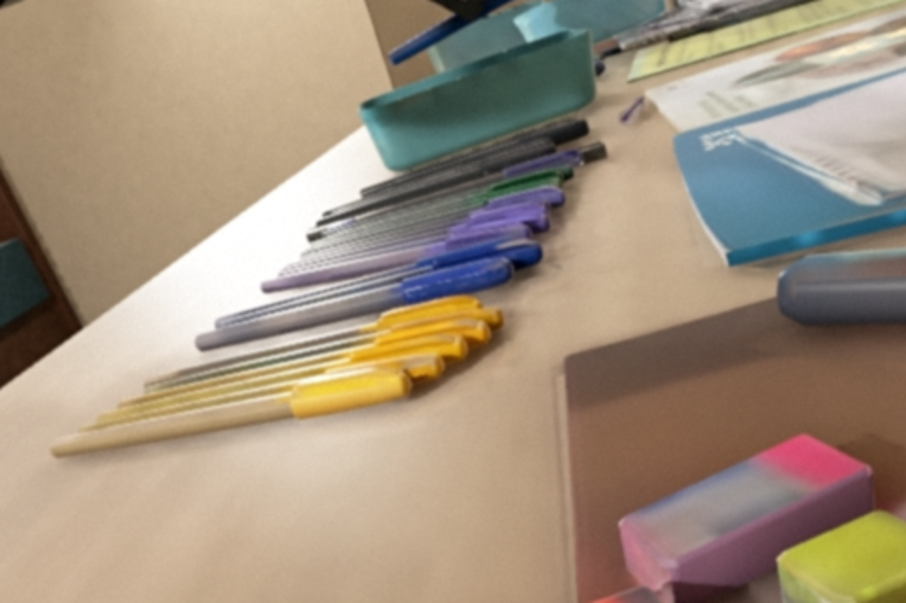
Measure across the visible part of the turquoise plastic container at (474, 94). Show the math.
Real span ~ 16.6 cm
Edge pixels: (371, 141), (594, 62)
Apparent span = sqrt((594 - 371)**2 + (141 - 62)**2) = 237 px
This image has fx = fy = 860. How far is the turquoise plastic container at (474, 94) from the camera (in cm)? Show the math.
Distance from the camera = focal length * real span / apparent span = 860 * 16.6 / 237 = 60.2 cm
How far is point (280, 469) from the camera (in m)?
0.235
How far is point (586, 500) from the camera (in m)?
0.165
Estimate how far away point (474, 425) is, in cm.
22.1
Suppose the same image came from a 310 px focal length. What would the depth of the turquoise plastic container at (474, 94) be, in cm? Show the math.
Distance from the camera = focal length * real span / apparent span = 310 * 16.6 / 237 = 21.7 cm
